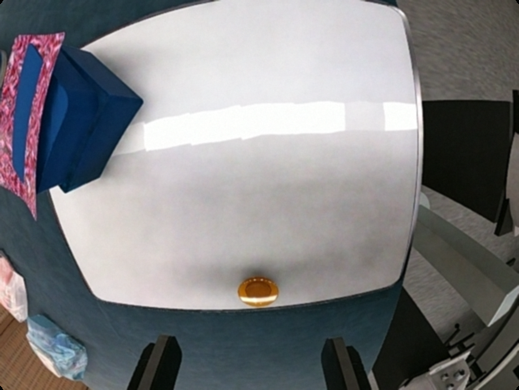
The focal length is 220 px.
[request] For the fingertips to meet the light blue wet wipes pack near [56, 340], what sideways, vertical and forward/back shift is required?
[reply] 32.3 centimetres left, 18.2 centimetres down and 4.5 centimetres forward
[request] fingers to the spot at [370, 209] how far
[reply] Approximately 11.3 centimetres
[request] Tell me the gap between the fingertips and the spot at [86, 135].
[reply] Approximately 13.4 centimetres
[request] In the end effector frame, what up/down move lines me up with the spot at [377, 213]?
[reply] 4.6 centimetres up
